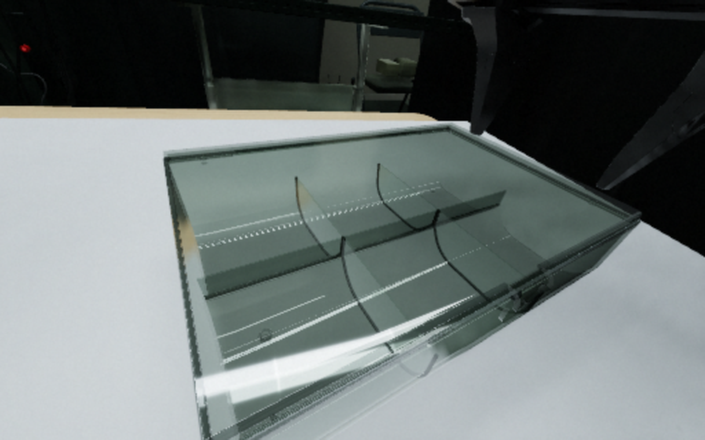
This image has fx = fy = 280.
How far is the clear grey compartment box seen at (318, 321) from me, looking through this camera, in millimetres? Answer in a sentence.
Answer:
It's roughly 66 mm from the lens.
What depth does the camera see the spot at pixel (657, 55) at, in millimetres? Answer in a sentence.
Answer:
It's roughly 725 mm from the lens.
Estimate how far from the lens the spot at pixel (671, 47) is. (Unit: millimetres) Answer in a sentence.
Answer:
The camera is 700 mm from the spot at pixel (671, 47).
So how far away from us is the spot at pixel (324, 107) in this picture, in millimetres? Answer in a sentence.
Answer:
I'd estimate 1565 mm.
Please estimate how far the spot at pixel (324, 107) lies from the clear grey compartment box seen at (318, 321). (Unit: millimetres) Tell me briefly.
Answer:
Just about 1637 mm.
